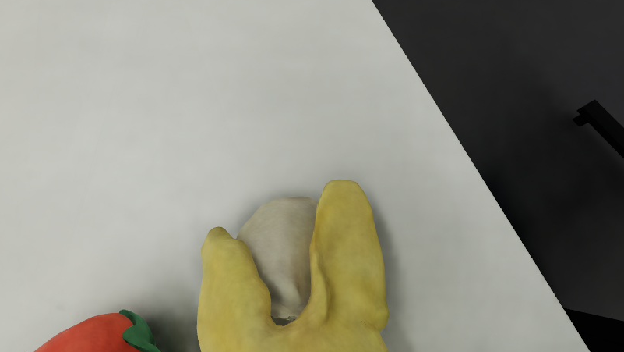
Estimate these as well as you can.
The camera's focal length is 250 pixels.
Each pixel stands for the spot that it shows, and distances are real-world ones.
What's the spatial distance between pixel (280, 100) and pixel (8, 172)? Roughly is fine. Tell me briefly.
Close to 6 inches.
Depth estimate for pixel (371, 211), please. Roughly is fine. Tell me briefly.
The camera is 4 inches from pixel (371, 211).
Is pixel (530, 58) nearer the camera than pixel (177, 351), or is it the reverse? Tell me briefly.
Pixel (177, 351) is closest.
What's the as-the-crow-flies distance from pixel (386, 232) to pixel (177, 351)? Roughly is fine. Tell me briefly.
4 inches or so.
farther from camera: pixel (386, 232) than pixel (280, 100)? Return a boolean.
false
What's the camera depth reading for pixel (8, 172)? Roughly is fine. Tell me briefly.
5 inches.
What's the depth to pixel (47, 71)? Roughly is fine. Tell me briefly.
6 inches from the camera.
